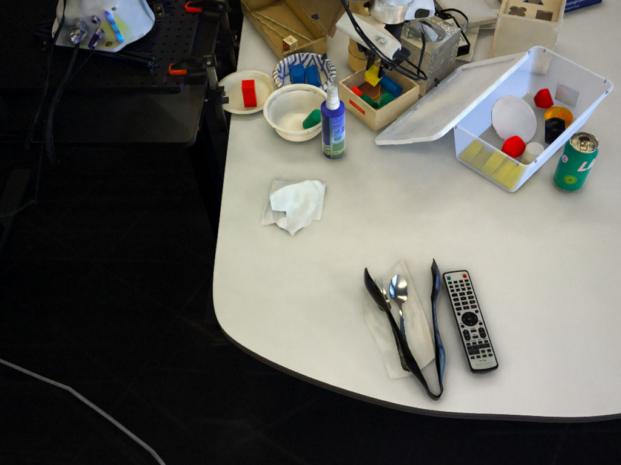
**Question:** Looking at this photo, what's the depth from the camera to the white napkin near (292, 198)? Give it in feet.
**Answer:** About 4.5 feet from the camera.

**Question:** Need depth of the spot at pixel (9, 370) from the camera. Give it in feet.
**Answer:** Estimated at 6.6 feet.

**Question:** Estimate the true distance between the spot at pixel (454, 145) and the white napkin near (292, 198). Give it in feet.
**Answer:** Roughly 1.3 feet.

